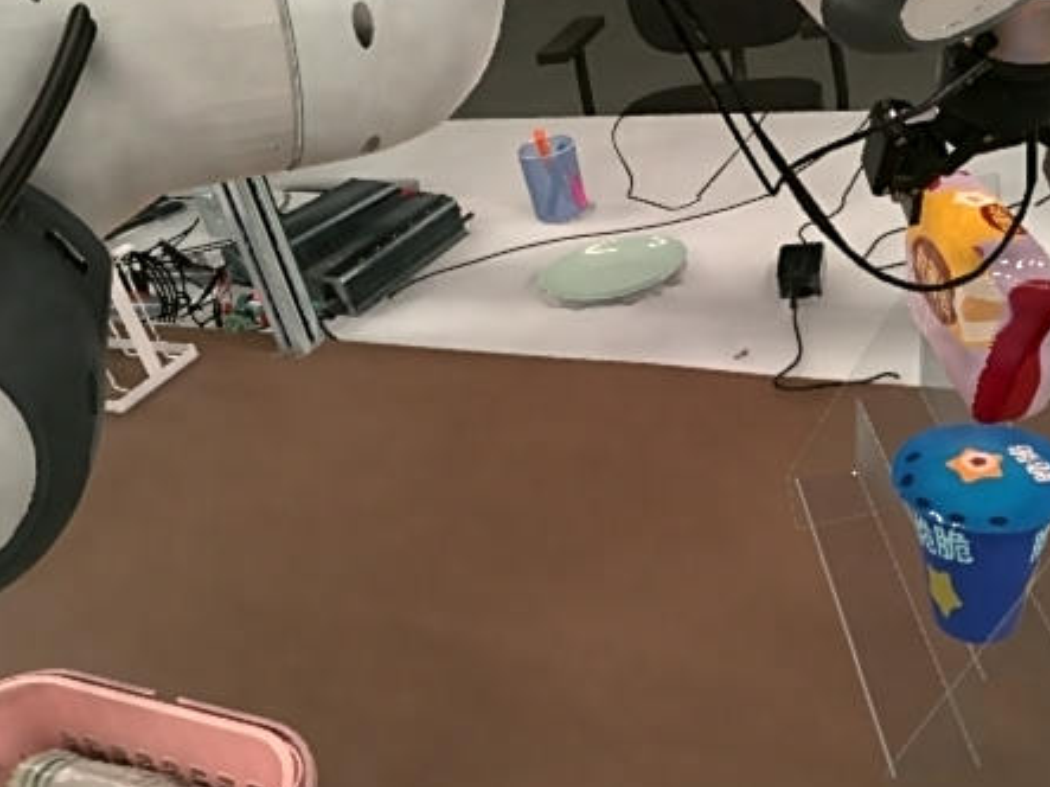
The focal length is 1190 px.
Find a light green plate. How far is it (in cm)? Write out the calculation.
Position in the image: (610, 276)
Edges: (538, 283), (687, 253)
Apparent size = √((687 - 538)² + (283 - 253)²) = 152 px
Physical size ≈ 18.9 cm
Depth = focal length · physical size / apparent size = 1190 · 18.9 / 152 = 148.0 cm
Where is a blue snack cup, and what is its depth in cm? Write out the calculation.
Position in the image: (949, 480)
Edges: (926, 586), (1013, 426)
Apparent size = √((1013 - 926)² + (586 - 426)²) = 182 px
Physical size ≈ 10.8 cm
Depth = focal length · physical size / apparent size = 1190 · 10.8 / 182 = 70.6 cm
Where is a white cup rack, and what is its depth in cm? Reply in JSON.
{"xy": [124, 304], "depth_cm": 141.1}
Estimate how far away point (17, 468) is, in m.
0.29
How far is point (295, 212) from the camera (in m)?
1.74
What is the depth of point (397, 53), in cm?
35.6
